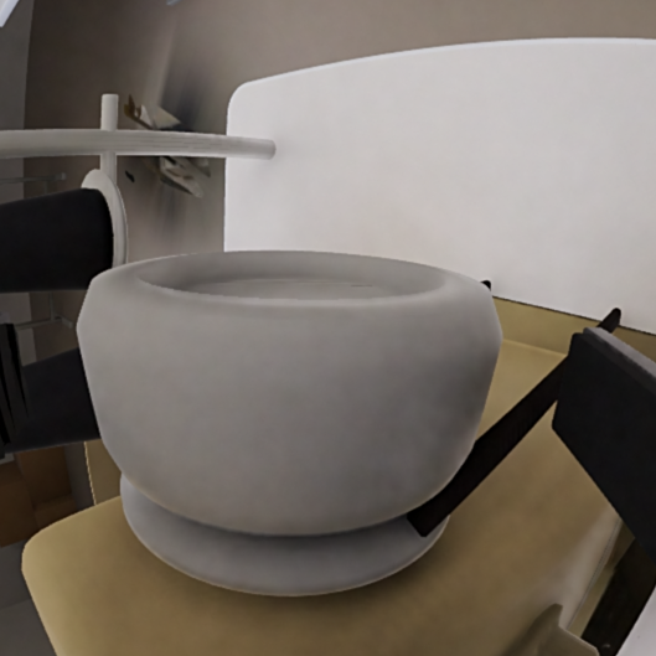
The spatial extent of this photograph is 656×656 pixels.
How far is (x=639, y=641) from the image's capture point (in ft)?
0.70

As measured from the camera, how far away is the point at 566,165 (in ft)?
0.72

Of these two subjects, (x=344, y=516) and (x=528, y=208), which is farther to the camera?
(x=528, y=208)

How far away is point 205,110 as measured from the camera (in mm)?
1626

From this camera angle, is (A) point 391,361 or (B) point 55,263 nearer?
(A) point 391,361

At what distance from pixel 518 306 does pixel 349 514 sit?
21.2 centimetres

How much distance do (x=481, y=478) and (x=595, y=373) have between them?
1.37 inches

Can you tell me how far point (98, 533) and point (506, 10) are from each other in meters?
1.13

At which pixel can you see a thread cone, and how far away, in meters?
[68,234], 0.245 meters

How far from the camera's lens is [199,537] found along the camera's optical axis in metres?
0.08

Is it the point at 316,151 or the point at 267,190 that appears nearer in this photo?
the point at 316,151

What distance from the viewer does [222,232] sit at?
5.428 ft

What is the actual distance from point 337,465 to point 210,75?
1813mm

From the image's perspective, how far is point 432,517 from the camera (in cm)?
8.0

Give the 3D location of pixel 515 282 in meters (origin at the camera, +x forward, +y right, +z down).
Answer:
(0.252, 0.099, -0.025)

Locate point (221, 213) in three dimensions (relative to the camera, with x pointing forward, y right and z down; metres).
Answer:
(1.644, -0.359, -0.388)

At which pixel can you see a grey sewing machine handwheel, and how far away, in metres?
(288, 368), 0.058 metres

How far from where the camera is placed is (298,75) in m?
0.33

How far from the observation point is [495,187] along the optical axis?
0.820 ft
